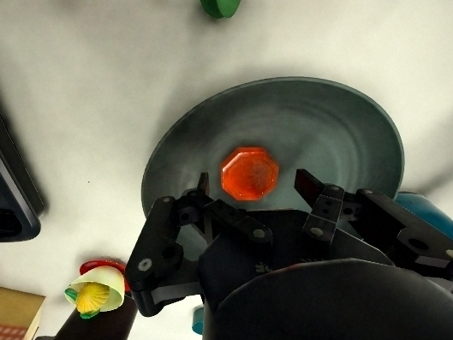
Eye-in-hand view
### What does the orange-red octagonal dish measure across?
2.3 in.

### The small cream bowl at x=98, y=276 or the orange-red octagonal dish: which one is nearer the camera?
The orange-red octagonal dish.

